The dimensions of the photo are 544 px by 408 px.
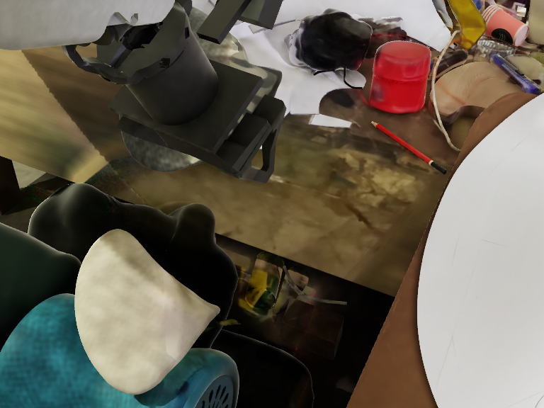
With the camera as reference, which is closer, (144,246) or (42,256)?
(42,256)

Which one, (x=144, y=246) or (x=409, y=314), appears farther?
(x=144, y=246)

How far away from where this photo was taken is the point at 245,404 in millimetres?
1023

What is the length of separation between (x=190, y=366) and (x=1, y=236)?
1.250 feet

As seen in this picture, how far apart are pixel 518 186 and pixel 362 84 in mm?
316

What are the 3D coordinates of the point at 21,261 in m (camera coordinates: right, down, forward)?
(-0.346, 0.079, 0.910)

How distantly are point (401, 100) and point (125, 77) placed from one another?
61.6 centimetres

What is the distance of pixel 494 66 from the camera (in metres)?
1.054

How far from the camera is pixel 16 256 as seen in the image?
91.6 centimetres

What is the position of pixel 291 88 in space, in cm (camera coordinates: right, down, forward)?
(3.0, -18.0, 102.5)

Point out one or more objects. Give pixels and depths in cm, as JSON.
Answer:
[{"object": "brown drawing board", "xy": [390, 380], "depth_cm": 77.3}, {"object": "red jar", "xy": [397, 95], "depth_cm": 94.5}]

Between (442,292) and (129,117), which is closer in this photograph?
(129,117)

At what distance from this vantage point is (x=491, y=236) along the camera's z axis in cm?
79.2

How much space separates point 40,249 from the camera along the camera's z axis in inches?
36.64

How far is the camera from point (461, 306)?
77.3 cm

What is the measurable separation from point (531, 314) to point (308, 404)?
1.315 feet

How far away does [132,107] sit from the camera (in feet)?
1.587

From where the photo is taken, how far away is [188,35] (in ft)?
1.375
